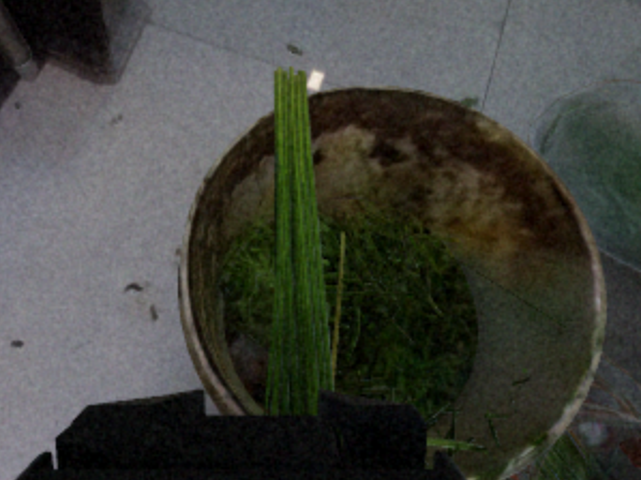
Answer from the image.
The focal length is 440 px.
[request] What's the distance from my viewpoint to the surface at (331, 196) in cm?
[reply] 51.2 cm
[request] Depth to the surface at (517, 262), please. Measure in cm.
[reply] 41.1 cm
[request] depth of the surface at (594, 198)
Measure in cm.
[reply] 70.7 cm
[request] From the camera, how far is the surface at (507, 185) in cm?
[reply] 39.4 cm
[request] How far does the surface at (507, 185) sit from the surface at (416, 440) in cm?
[reply] 32.0 cm
[request] Is the surface at (416, 440) further back in the scene than the surface at (243, 461)?
[reply] Yes
